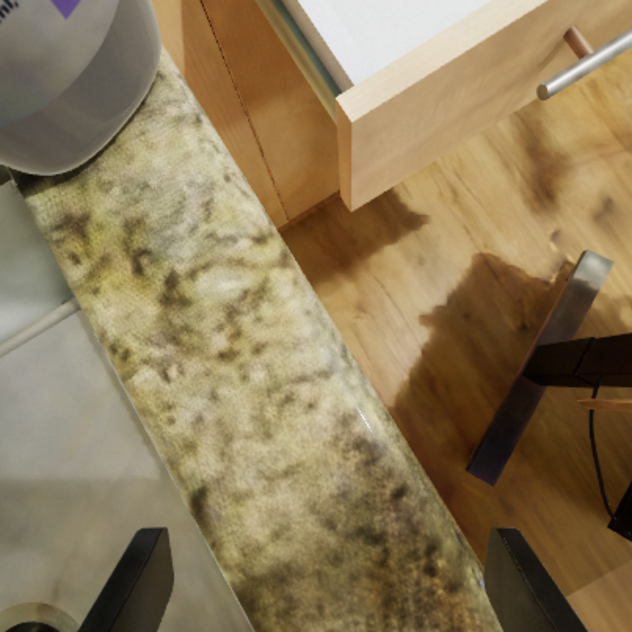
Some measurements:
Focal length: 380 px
<question>Give the depth of point (x=427, y=118) relative to the camera.</question>
<answer>269 millimeters</answer>
<question>Measure the straight-line distance from point (x=220, y=168) to point (x=385, y=320).</question>
<answer>863 millimeters</answer>
<question>Check the photo: how much farther is point (x=220, y=168) than point (x=458, y=585)?</question>
<answer>43 millimeters</answer>
<question>Determine whether point (x=47, y=278) or point (x=79, y=33) is closer to the camera.</question>
<answer>Point (x=79, y=33)</answer>
<question>Could you work out the distance between point (x=294, y=295) and point (x=79, y=33)?</question>
<answer>118 millimeters</answer>
<question>Between point (x=427, y=118) and point (x=458, y=585), how far is it?</question>
<answer>269 millimeters</answer>
<question>Let me know the depth of point (x=294, y=295).</question>
<answer>168 millimeters</answer>
